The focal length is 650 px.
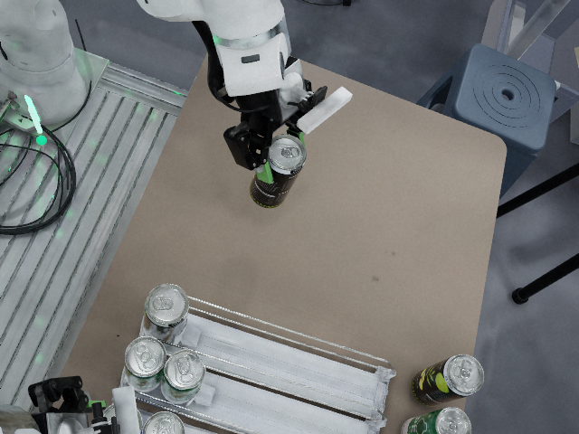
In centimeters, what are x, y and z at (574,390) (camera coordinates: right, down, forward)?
(91.0, 55.2, 206.7)

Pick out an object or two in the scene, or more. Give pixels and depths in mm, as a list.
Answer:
- green can (150, 366): 808 mm
- white can rack (264, 355): 973 mm
- black can (286, 157): 867 mm
- tripod (550, 182): 1930 mm

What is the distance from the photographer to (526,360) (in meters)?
2.072

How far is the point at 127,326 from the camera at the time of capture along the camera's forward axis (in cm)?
95.6

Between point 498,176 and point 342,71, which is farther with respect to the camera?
point 342,71

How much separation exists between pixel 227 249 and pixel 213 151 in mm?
177

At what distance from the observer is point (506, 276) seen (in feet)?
7.146

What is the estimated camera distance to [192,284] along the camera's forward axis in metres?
1.002

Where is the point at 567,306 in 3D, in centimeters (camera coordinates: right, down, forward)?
(93.6, 30.3, 218.2)

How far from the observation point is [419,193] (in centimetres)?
115.7

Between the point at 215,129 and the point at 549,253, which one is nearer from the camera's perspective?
the point at 215,129

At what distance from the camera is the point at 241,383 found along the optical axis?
3.114 ft

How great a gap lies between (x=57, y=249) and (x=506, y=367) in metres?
1.487

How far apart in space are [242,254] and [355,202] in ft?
0.730

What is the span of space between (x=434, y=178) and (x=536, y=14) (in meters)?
1.451

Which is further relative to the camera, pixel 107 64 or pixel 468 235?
pixel 107 64

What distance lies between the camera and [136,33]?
224.4 centimetres

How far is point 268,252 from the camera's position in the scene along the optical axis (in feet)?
3.445
